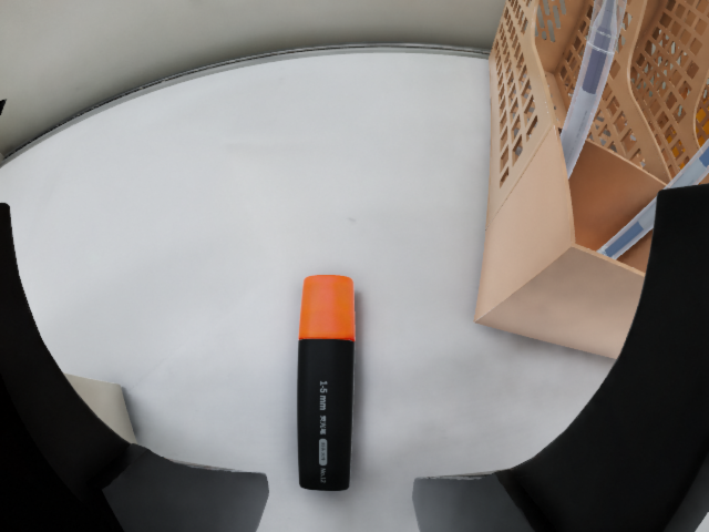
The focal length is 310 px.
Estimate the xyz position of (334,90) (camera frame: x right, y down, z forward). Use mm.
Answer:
(-18, -156, 244)

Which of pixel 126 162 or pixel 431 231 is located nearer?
pixel 431 231

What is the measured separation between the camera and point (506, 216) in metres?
0.15

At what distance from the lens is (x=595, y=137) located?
0.580 ft

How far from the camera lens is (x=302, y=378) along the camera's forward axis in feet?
0.44

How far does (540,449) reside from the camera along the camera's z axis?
129mm

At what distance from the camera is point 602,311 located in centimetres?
10.4

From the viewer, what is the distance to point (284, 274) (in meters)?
0.17

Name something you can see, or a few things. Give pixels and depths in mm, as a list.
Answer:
- black highlighter (334,396): 129 mm

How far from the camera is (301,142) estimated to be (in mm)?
216

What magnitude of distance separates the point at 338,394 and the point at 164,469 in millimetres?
97

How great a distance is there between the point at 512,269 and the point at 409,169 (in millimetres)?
111

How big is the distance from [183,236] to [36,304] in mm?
165

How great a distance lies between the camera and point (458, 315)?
16.3 centimetres

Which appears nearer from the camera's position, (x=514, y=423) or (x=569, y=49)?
(x=514, y=423)

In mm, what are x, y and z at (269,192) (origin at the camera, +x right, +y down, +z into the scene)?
(-56, -49, 196)

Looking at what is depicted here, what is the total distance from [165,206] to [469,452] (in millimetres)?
249

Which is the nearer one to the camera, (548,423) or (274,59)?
(548,423)
